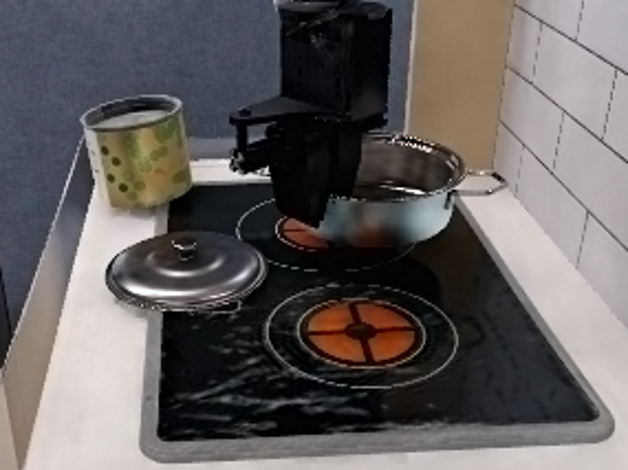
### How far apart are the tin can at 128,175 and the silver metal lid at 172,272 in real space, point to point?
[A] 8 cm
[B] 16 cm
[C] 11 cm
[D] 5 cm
[C]

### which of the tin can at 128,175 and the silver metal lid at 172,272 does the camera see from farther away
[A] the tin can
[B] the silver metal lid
[A]

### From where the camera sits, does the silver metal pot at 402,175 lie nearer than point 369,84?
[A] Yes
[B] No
[B]

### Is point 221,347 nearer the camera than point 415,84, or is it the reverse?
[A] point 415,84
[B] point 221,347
[B]

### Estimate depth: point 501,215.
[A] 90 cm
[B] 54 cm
[B]

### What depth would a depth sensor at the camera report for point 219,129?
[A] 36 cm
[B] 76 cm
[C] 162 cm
[B]

